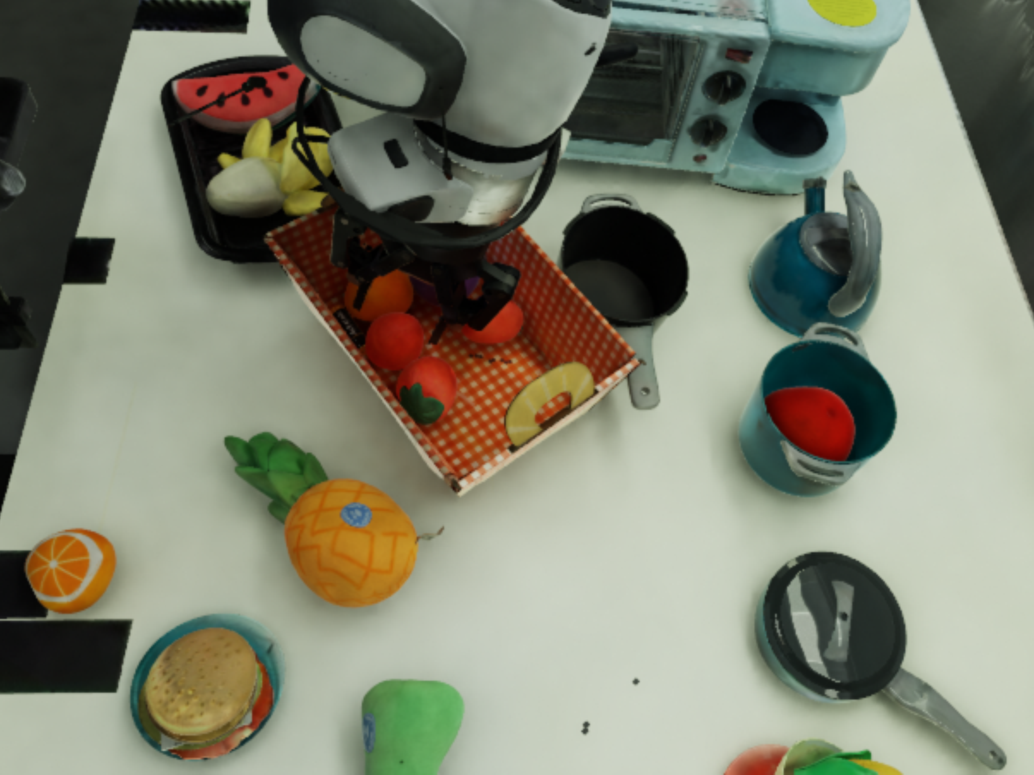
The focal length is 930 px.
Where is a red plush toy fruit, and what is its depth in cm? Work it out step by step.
Pixel: (400, 335)
Opposite edges: (365, 341), (423, 341)
Span in pixels = 423 - 365 = 58 px
Actual span: about 4.8 cm
Depth = focal length * actual span / span in pixels = 930 * 4.8 / 58 = 77.0 cm
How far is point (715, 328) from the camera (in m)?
0.87
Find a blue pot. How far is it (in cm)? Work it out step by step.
Pixel: (861, 388)
Opposite edges: (752, 469), (871, 363)
Span in pixels = sqrt((871 - 752)^2 + (469 - 363)^2) = 159 px
Actual span: about 13.3 cm
Depth = focal length * actual span / span in pixels = 930 * 13.3 / 159 = 77.8 cm
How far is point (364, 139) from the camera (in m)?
0.57
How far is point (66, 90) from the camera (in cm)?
189.7
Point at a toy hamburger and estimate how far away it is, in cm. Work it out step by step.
Pixel: (198, 686)
Opposite edges: (154, 739), (253, 651)
Span in pixels = sqrt((253 - 154)^2 + (739 - 651)^2) = 132 px
Actual span: about 8.4 cm
Depth = focal length * actual span / span in pixels = 930 * 8.4 / 132 = 59.2 cm
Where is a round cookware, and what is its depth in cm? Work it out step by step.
Pixel: (810, 616)
Opposite edges: (835, 552), (835, 699)
Span in pixels = 699 - 552 = 147 px
Actual span: about 11.3 cm
Depth = focal length * actual span / span in pixels = 930 * 11.3 / 147 = 71.5 cm
